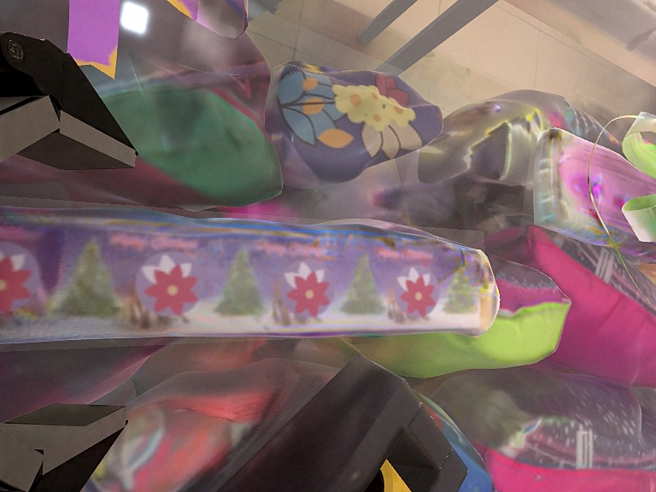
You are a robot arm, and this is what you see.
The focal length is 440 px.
Query: Find the distance between the green ribbon bow @ (635,153) and the camera. Use mm.
Result: It's about 275 mm away.
Query: Find the distance between the long wrapped gift @ (383,288) and the camera. Use mm.
Result: It's about 211 mm away.
Query: Find the distance between point (179,249) and the camera. Use mm.
Result: It's about 174 mm away.
